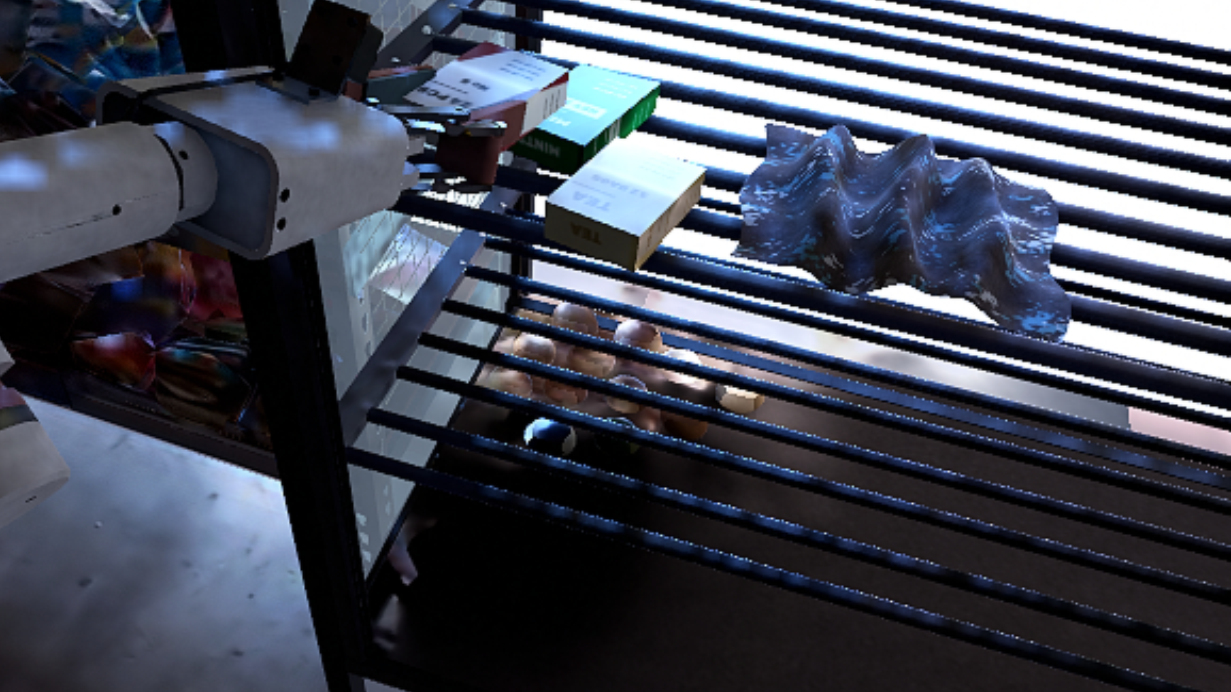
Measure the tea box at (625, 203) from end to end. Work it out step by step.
True size ≈ 6.4 cm
Endpoints: (567, 181), (677, 223)
Apparent size = √((677 − 567)² + (223 − 181)²) = 118 px
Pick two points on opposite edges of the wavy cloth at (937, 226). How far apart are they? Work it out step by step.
True size ≈ 16.8 cm
Endpoints: (747, 180), (1049, 253)
Apparent size = √((1049 − 747)² + (253 − 180)²) = 311 px
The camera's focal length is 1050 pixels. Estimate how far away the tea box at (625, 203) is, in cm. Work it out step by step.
Distance = focal length × true size / apparent size = 1050 × 6.4 / 118 = 56.9 cm
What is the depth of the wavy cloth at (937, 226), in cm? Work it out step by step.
Distance = focal length × true size / apparent size = 1050 × 16.8 / 311 = 56.7 cm
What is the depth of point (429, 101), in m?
0.527
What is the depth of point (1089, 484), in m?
1.096
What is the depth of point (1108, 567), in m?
0.743
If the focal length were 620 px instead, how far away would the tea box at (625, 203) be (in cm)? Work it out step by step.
Distance = focal length × true size / apparent size = 620 × 6.4 / 118 = 33.6 cm
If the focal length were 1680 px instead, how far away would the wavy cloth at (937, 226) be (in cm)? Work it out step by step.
Distance = focal length × true size / apparent size = 1680 × 16.8 / 311 = 90.8 cm
